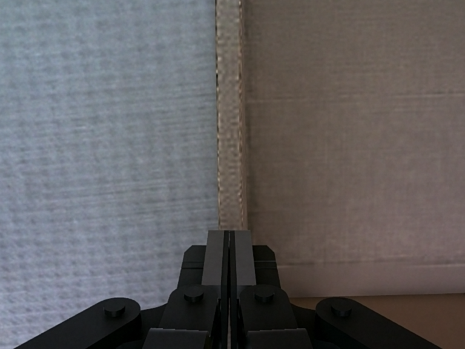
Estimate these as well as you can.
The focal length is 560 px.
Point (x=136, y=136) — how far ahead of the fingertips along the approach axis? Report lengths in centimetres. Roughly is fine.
18 cm
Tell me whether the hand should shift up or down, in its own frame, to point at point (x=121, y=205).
down
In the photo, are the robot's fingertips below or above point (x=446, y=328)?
above
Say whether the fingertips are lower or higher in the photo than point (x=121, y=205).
lower
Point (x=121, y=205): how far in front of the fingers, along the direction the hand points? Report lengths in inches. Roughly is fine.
7 in
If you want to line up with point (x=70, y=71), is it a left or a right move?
left
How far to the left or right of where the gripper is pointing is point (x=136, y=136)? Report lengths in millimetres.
left 59 mm
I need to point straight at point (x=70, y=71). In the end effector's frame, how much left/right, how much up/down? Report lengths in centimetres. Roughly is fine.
left 10 cm and up 3 cm
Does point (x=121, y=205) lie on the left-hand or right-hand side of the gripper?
left
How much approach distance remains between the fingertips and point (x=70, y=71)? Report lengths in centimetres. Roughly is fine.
18 cm
